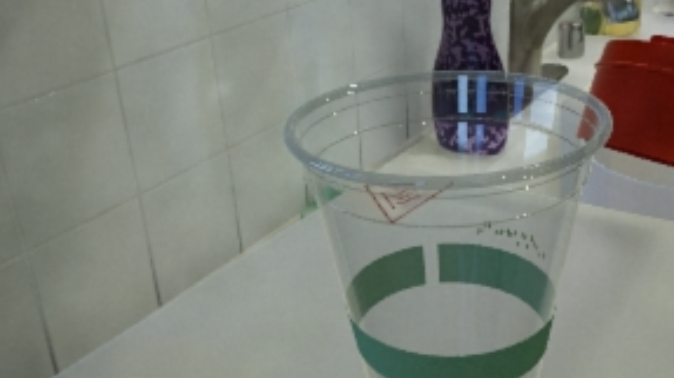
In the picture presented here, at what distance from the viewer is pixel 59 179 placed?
0.613 metres

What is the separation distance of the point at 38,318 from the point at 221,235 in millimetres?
203

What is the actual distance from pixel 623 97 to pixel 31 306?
0.451 m

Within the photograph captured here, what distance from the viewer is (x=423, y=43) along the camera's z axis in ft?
3.396

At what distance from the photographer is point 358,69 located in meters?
0.919

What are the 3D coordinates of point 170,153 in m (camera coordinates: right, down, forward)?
(-0.146, -0.031, 0.701)

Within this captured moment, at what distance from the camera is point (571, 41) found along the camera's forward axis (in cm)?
133.1

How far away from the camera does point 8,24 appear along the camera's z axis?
0.554 m

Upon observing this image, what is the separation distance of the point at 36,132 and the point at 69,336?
171 millimetres

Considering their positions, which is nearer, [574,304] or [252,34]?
[574,304]

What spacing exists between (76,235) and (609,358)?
457 millimetres

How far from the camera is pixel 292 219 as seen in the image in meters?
0.866

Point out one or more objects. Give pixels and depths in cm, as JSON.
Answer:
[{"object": "purple soap bottle", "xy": [475, 41], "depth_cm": 94.7}, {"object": "clear cup", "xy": [435, 264], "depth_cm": 20.7}]

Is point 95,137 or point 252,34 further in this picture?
point 252,34

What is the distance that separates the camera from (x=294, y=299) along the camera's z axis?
352 mm

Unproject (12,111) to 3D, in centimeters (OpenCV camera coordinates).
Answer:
(-22.9, -5.5, 56.9)

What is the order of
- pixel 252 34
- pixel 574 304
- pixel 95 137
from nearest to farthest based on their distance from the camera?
pixel 574 304 < pixel 95 137 < pixel 252 34

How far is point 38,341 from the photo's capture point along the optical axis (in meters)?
0.625
